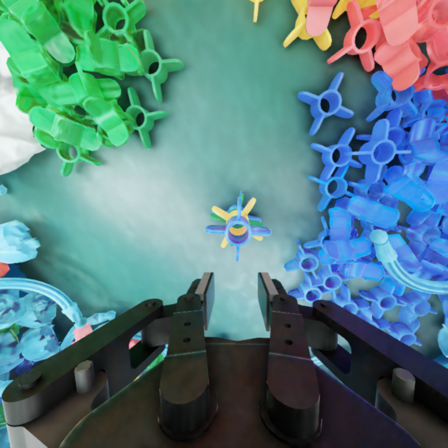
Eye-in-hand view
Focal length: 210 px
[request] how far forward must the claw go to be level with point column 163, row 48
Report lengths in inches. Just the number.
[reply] 3.1
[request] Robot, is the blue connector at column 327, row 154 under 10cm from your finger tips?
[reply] No
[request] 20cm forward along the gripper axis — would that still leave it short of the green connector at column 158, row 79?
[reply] No
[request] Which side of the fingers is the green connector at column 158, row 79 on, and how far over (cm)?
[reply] 7.5 left
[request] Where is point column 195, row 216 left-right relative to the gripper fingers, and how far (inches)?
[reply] 1.9 left
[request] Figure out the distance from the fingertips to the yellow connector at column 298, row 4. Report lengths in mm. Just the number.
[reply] 246
